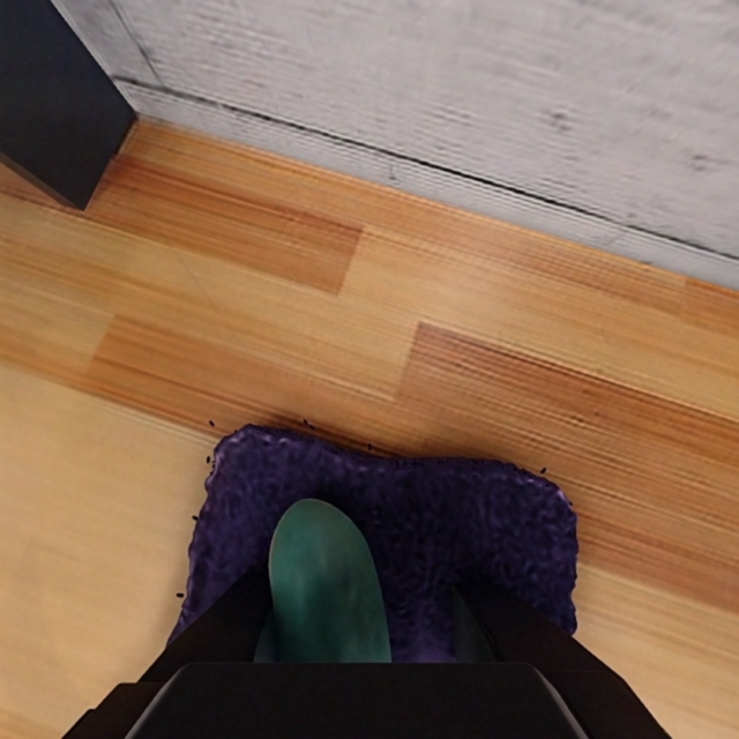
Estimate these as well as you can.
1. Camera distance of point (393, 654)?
74 millimeters
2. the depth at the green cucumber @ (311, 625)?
54 millimeters
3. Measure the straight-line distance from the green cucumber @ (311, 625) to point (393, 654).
37 millimeters
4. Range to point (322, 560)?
58 millimeters
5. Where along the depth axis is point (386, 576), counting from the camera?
75 millimeters
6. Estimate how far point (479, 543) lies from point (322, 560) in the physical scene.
45 millimeters
